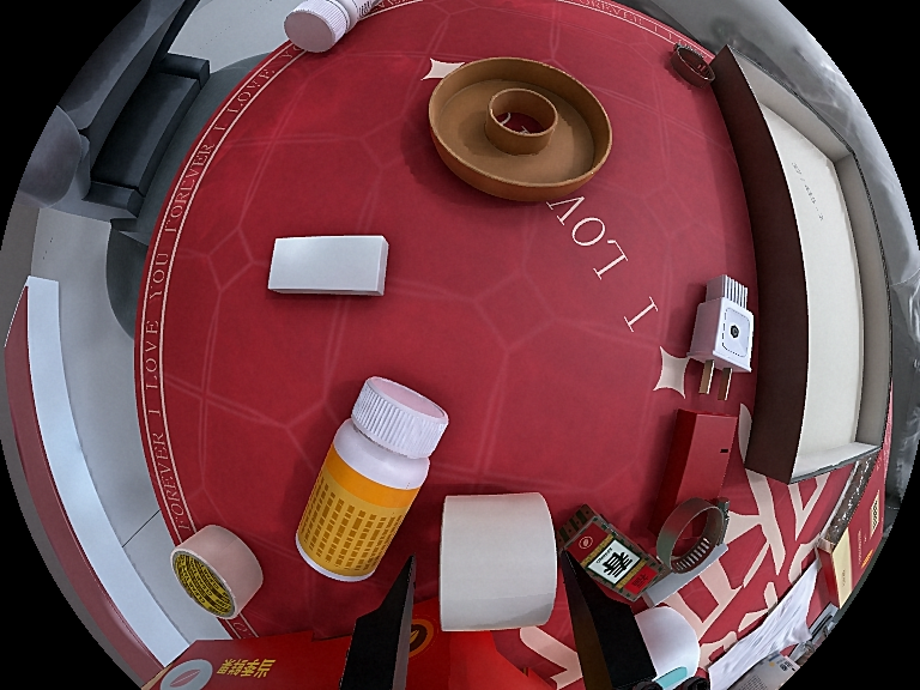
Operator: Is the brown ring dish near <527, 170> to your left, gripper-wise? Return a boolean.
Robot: False
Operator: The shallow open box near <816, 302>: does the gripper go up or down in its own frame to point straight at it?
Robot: Up
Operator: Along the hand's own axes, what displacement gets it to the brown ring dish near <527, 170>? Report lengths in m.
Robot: Right by 0.020 metres, up by 0.144 metres and forward by 0.064 metres
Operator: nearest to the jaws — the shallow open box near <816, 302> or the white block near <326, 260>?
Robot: The white block
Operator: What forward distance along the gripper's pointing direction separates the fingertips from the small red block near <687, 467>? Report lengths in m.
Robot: 0.017 metres
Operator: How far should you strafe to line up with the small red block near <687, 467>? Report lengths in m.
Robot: Right by 0.091 metres
